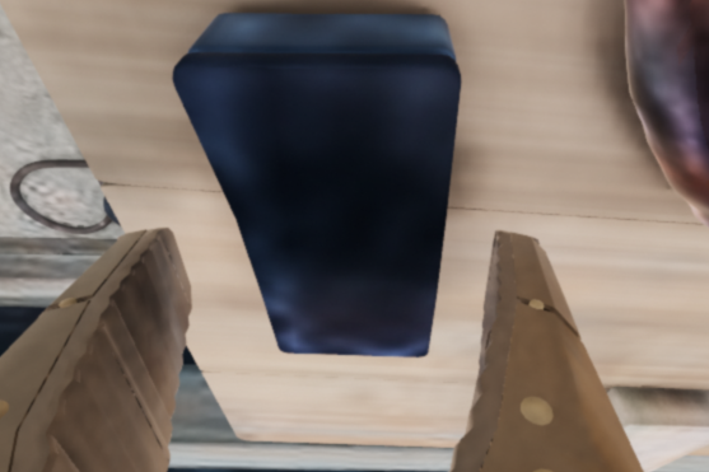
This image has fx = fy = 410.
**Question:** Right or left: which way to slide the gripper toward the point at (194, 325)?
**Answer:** left

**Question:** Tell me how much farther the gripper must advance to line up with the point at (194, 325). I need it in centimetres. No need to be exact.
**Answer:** 4

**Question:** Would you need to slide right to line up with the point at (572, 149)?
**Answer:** yes

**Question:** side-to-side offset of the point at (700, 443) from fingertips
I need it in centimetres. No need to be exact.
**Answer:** 22 right

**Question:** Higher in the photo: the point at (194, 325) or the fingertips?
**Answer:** the fingertips

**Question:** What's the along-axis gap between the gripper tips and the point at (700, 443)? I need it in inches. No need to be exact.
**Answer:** 2

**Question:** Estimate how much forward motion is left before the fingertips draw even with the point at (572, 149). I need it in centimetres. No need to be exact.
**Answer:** 2

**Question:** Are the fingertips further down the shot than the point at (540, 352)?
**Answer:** no

